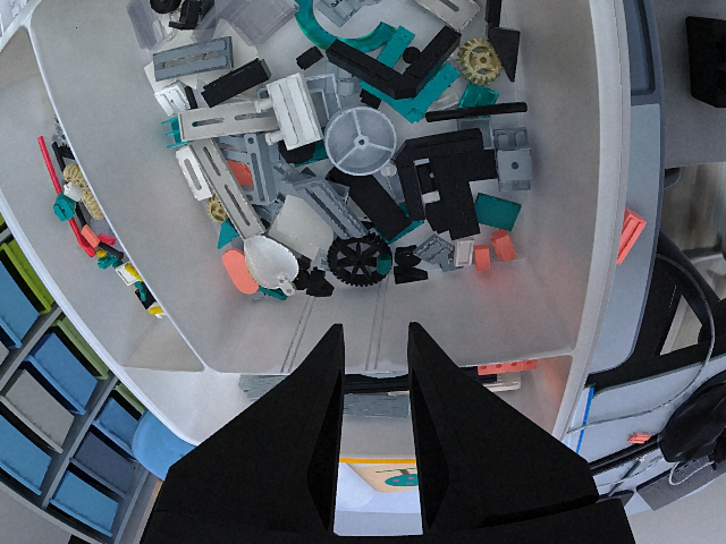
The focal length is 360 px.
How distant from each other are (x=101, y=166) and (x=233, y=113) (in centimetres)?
6.8

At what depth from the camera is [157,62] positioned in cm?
14.1

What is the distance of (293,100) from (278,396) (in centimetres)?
12.2

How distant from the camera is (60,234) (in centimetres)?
17.3

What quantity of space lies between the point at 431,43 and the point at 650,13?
125 mm

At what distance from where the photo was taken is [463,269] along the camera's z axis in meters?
0.206

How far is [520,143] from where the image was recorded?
15.3 cm

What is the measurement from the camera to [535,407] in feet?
0.691

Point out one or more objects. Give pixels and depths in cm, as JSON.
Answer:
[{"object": "black cog", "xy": [342, 246], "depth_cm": 19.9}, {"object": "slotted rectangular bar", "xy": [242, 126], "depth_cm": 15.8}, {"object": "white leaf blade", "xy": [268, 262], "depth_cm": 21.5}, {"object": "tan cog", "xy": [492, 57], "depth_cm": 13.2}, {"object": "black bag", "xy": [708, 414], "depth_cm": 25.6}]

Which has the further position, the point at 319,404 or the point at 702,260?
the point at 702,260

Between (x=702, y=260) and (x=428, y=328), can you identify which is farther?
(x=702, y=260)

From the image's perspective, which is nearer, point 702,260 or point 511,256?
point 511,256

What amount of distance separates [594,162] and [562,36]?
43mm

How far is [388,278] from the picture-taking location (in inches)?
8.54

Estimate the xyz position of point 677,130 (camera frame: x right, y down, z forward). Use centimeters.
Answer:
(60.1, -27.0, 46.4)

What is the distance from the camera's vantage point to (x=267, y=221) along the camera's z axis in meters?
0.205

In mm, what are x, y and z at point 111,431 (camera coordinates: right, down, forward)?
(-965, 612, 1055)

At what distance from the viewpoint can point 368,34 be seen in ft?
0.446
